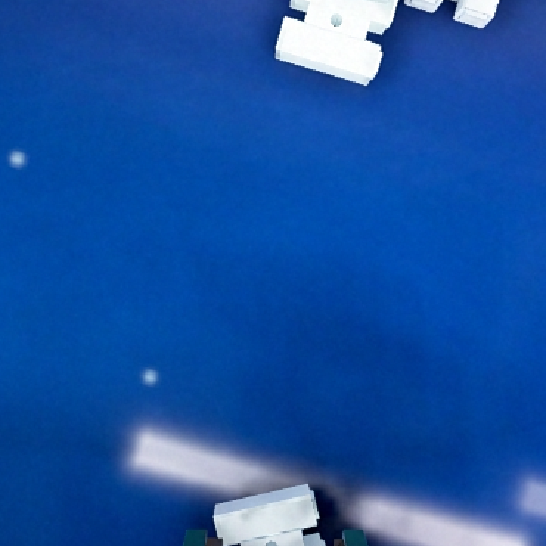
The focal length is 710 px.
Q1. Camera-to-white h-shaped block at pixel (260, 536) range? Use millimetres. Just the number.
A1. 142

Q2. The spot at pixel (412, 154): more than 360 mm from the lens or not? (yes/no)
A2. No

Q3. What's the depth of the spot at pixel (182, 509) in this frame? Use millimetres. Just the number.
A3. 155

